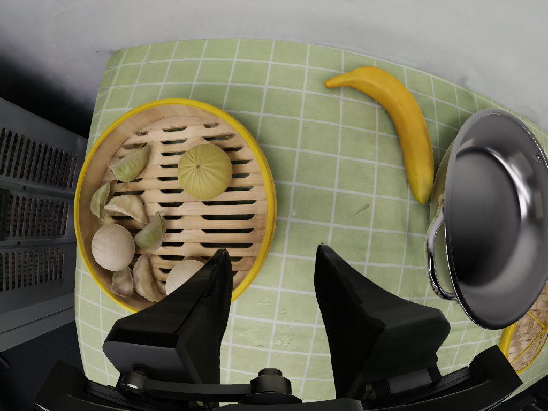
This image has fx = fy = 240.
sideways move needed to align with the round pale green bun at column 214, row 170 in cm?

Measured left/right from the fingertips, the round pale green bun at column 214, row 170 sits 5.1 centimetres to the left.

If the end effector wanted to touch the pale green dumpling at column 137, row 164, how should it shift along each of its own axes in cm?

For the tool tip to get to the pale green dumpling at column 137, row 164, move it 14.3 centimetres to the left, 2.2 centimetres up and 13.4 centimetres forward.

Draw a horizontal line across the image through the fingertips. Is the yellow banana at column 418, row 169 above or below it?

The yellow banana at column 418, row 169 appears above the fingertips in the image.

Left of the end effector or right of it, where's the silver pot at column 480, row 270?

In the photo, the silver pot is found to the right of the gripper.

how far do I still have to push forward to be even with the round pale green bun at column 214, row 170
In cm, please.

The forward offset of the round pale green bun at column 214, row 170 from the gripper's fingertips along the approach axis is 10.5 centimetres.

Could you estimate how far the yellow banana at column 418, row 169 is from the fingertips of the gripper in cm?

The yellow banana lies roughly 21.0 centimetres from the fingertips.

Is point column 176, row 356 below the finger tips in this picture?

Yes.

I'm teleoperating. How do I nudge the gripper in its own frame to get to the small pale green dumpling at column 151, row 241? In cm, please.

The hand-frame displacement from the fingertips to the small pale green dumpling at column 151, row 241 is 12.1 centimetres to the left, 4.9 centimetres down and 9.6 centimetres forward.

